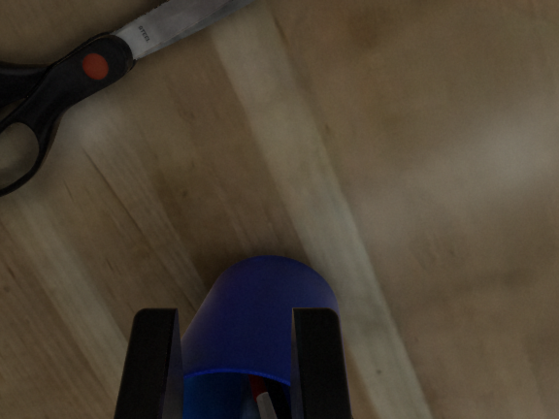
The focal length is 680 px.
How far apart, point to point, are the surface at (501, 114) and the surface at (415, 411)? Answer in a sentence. Measured in 3D, the distance from the surface at (501, 114) to the surface at (415, 411) is 156 millimeters.
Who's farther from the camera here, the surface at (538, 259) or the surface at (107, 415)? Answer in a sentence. Seen from the camera, of the surface at (538, 259) and the surface at (107, 415) the further one is the surface at (107, 415).
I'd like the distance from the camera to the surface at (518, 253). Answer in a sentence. From where the picture was taken, the surface at (518, 253) is about 297 millimeters away.
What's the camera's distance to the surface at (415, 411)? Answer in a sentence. The surface at (415, 411) appears at a camera distance of 340 millimeters.
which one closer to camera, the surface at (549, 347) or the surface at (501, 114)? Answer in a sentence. Depth-wise, of the surface at (549, 347) and the surface at (501, 114), the nearer is the surface at (501, 114).
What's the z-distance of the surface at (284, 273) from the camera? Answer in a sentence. The range from the camera to the surface at (284, 273) is 292 millimeters.
